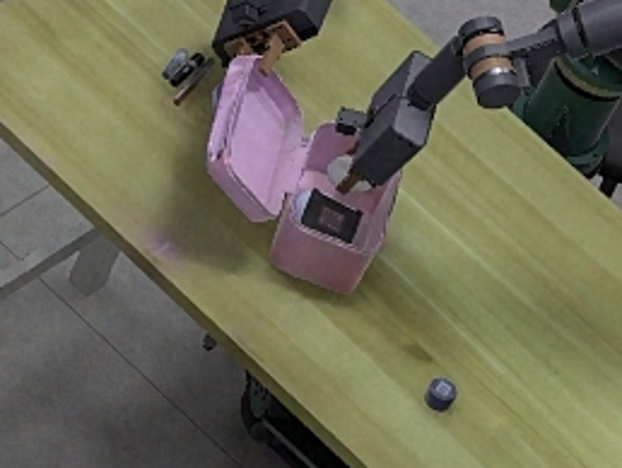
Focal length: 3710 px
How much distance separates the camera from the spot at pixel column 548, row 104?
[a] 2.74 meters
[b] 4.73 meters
b
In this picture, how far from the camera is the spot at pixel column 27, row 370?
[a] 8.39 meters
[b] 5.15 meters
b
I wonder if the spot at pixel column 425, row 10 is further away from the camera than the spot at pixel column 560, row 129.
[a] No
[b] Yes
b
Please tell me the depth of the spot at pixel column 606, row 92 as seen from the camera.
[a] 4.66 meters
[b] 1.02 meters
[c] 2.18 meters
a
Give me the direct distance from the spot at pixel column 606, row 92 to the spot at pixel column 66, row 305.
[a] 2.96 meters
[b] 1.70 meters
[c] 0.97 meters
c
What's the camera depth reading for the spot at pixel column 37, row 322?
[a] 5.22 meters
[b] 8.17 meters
a
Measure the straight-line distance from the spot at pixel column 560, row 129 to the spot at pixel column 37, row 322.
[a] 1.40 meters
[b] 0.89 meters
b
